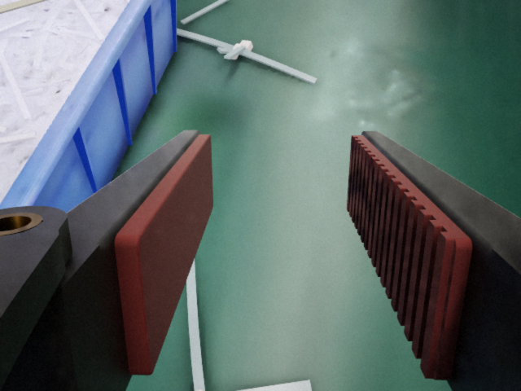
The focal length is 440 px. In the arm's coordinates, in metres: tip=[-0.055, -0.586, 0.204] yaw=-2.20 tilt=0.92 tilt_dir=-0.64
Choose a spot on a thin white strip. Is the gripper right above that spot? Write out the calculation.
Thin white strip: pixel (24, 135)
Spot straight below the gripper: (270, 317)
Offset right in the image ≈ -0.124 m
Offset up in the image ≈ 0.070 m
Image right, in the arm's axes = (cos(yaw), sin(yaw)) = (cos(-2.20), sin(-2.20)) = (-0.589, -0.808)
Image up, in the arm's axes = (-sin(yaw), cos(yaw)) = (0.808, -0.589)
Move = offset right × image right + offset up × image up = -0.124 × (-0.589, -0.808) + 0.070 × (0.808, -0.589) = (0.130, 0.059) m
Target = tip + move = (-0.055, -0.586) + (0.130, 0.059) = (0.075, -0.527) m
Distance to move = √(0.130² + 0.059²) = 0.143 m
Lined up (within 0.02 m)? 0.143 ≥ 0.02, so no
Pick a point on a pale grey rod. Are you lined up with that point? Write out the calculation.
Pale grey rod: pixel (213, 6)
Spot straight below the gripper: (270, 317)
Offset right in the image ≈ -0.050 m
Offset up in the image ≈ 0.262 m
Image right, in the arm's axes = (cos(yaw), sin(yaw)) = (cos(-2.20), sin(-2.20)) = (-0.589, -0.808)
Image up, in the arm's axes = (-sin(yaw), cos(yaw)) = (0.808, -0.589)
Move = offset right × image right + offset up × image up = -0.050 × (-0.589, -0.808) + 0.262 × (0.808, -0.589) = (0.241, -0.114) m
Target = tip + move = (-0.055, -0.586) + (0.241, -0.114) = (0.186, -0.700) m
Distance to move = √(0.241² + (-0.114)²) = 0.267 m
Lined up (within 0.02 m)? 0.267 ≥ 0.02, so no
